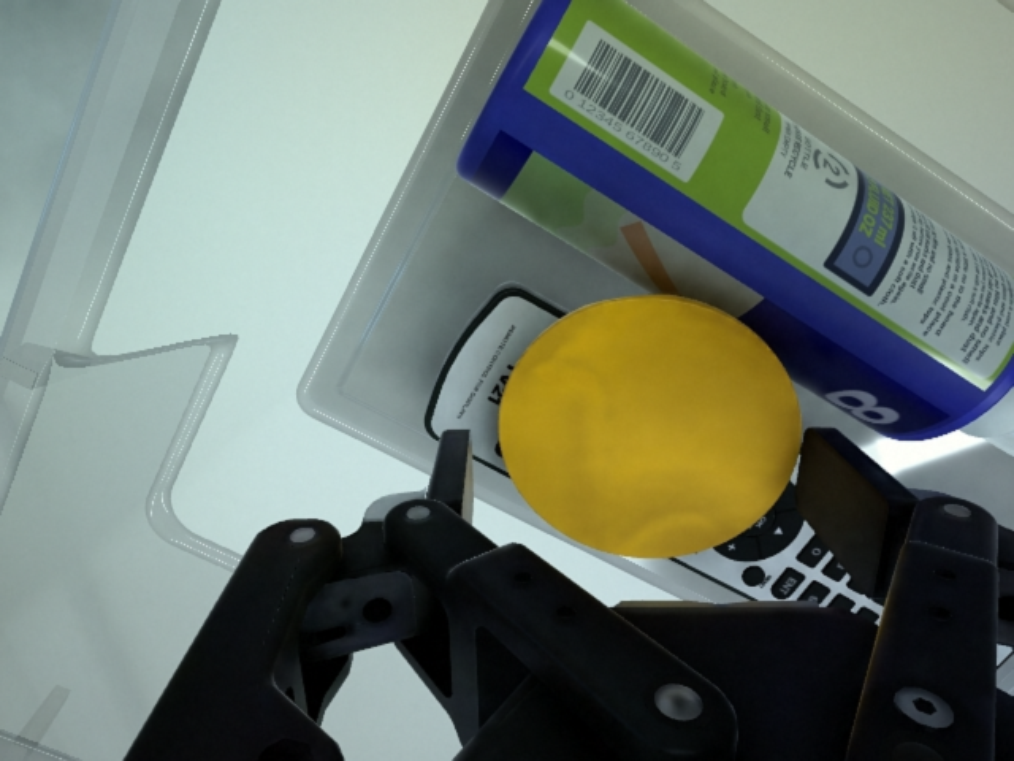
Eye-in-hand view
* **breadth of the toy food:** 7 centimeters
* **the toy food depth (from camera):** 17 centimeters
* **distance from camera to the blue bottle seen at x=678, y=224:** 14 centimeters
